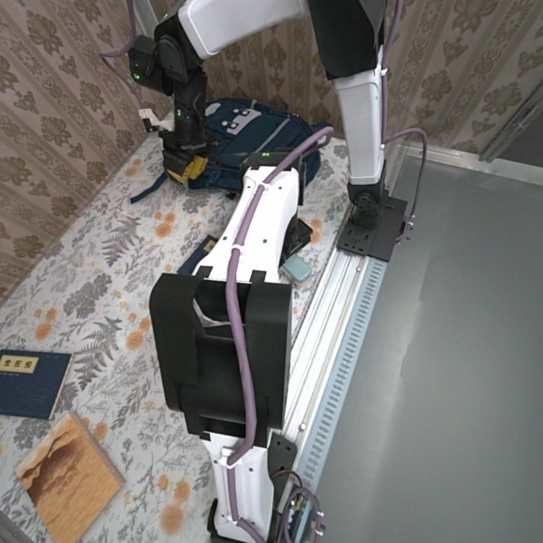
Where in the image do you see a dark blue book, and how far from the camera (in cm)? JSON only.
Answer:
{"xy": [36, 382], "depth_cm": 52.3}

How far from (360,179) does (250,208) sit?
336 mm

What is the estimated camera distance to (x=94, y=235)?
2.208 feet

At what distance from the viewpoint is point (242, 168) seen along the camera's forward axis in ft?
1.034

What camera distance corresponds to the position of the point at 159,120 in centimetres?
87.6

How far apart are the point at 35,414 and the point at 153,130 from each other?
2.080 feet

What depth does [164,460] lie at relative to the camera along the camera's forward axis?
45.2 cm

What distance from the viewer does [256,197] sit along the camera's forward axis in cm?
21.5

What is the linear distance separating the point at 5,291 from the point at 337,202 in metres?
0.918

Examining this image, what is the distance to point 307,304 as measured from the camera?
1.825ft

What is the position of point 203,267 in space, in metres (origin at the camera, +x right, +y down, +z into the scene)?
(-0.048, -0.003, 0.168)

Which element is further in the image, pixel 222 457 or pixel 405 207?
pixel 405 207

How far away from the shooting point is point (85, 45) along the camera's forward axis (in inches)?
23.99

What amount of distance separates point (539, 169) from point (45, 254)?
136.7 cm

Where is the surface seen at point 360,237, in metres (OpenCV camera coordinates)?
(0.213, -0.080, 0.573)

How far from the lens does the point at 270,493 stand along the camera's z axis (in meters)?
0.294

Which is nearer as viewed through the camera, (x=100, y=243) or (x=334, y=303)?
(x=334, y=303)
